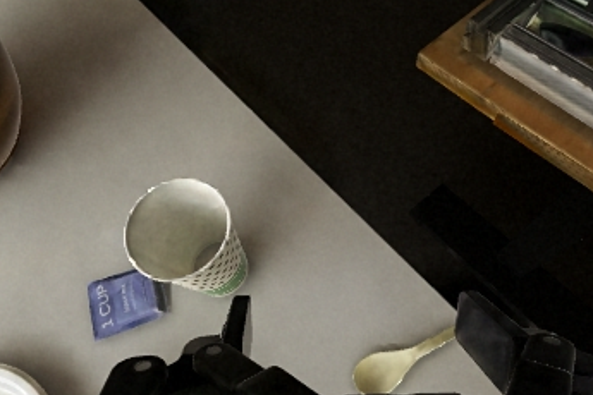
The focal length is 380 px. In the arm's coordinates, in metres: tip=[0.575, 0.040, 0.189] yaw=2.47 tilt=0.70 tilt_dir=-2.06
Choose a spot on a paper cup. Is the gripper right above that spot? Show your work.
Paper cup: pixel (172, 243)
Spot straight below the gripper: (346, 347)
Offset right in the picture ≈ -0.157 m
Offset up in the picture ≈ 0.100 m
Picture right, in the arm's axes = (cos(yaw), sin(yaw)) = (cos(2.47), sin(2.47)) = (-0.783, 0.622)
Picture up, in the arm's axes = (-sin(yaw), cos(yaw)) = (-0.622, -0.783)
Move = offset right × picture right + offset up × picture up = -0.157 × (-0.783, 0.622) + 0.100 × (-0.622, -0.783) = (0.061, -0.176) m
Target = tip + move = (0.575, 0.040) + (0.061, -0.176) = (0.636, -0.136) m
Length of the move = √(0.061² + (-0.176)²) = 0.186 m
Lined up (within 0.02 m)? 0.186 ≥ 0.02, so no
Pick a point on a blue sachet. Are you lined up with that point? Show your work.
Blue sachet: pixel (138, 301)
Spot straight below the gripper: (346, 347)
Offset right in the picture ≈ -0.210 m
Offset up in the picture ≈ 0.055 m
Picture right, in the arm's axes = (cos(yaw), sin(yaw)) = (cos(2.47), sin(2.47)) = (-0.783, 0.622)
Picture up, in the arm's axes = (-sin(yaw), cos(yaw)) = (-0.622, -0.783)
Move = offset right × picture right + offset up × picture up = -0.210 × (-0.783, 0.622) + 0.055 × (-0.622, -0.783) = (0.130, -0.174) m
Target = tip + move = (0.575, 0.040) + (0.130, -0.174) = (0.705, -0.134) m
Length of the move = √(0.130² + (-0.174)²) = 0.217 m
Lined up (within 0.02 m)? 0.217 ≥ 0.02, so no
